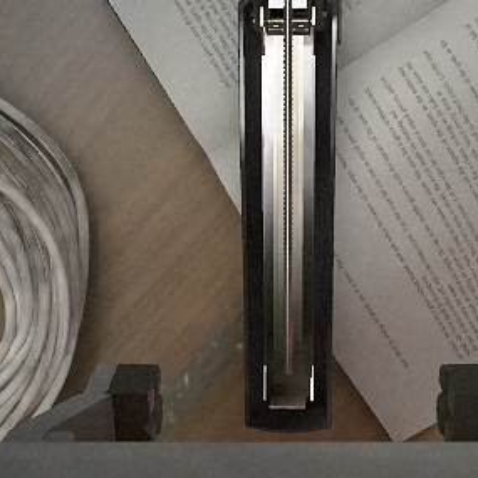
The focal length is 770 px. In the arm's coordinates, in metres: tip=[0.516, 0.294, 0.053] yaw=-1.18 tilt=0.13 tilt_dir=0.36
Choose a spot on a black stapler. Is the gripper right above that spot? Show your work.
Black stapler: pixel (289, 118)
Where the gripper would land: (293, 296)
Gap right in the picture ≈ -0.002 m
Gap up in the picture ≈ 0.061 m
Picture right, in the arm's axes = (cos(yaw), sin(yaw)) = (cos(-1.18), sin(-1.18)) = (0.381, -0.925)
Picture up, in the arm's axes = (-sin(yaw), cos(yaw)) = (0.925, 0.381)
Move = gap right × picture right + gap up × picture up = -0.002 × (0.381, -0.925) + 0.061 × (0.925, 0.381) = (0.056, 0.025) m
New position = tip + move = (0.516, 0.294) + (0.056, 0.025) = (0.572, 0.319) m
Distance to move = √(0.056² + 0.025²) = 0.061 m
Lined up (within 0.02 m)? 0.061 ≥ 0.02, so no
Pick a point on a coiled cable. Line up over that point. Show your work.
Coiled cable: pixel (41, 311)
Where the gripper would land: (293, 296)
Gap right in the picture ≈ -0.095 m
Gap up in the picture ≈ -0.011 m
Picture right, in the arm's axes = (cos(yaw), sin(yaw)) = (cos(-1.18), sin(-1.18)) = (0.381, -0.925)
Picture up, in the arm's axes = (-sin(yaw), cos(yaw)) = (0.925, 0.381)
Move = gap right × picture right + gap up × picture up = -0.095 × (0.381, -0.925) + (-0.011) × (0.925, 0.381) = (-0.046, 0.084) m
New position = tip + move = (0.516, 0.294) + (-0.046, 0.084) = (0.470, 0.378) m
Distance to move = √((-0.046)² + 0.084²) = 0.096 m
Lined up to begin with (within 0.02 m)? 0.096 ≥ 0.02, so no
